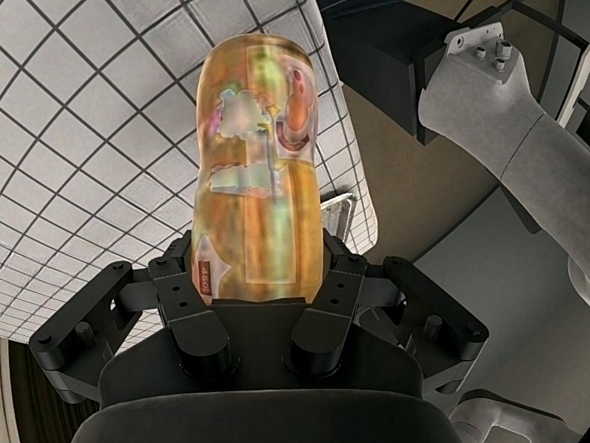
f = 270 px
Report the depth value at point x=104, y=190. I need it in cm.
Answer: 20.9
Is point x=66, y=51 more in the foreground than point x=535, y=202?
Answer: yes
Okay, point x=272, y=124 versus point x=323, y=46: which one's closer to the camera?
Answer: point x=272, y=124
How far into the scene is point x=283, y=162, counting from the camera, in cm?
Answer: 11.0
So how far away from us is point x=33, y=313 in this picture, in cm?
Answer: 27.4
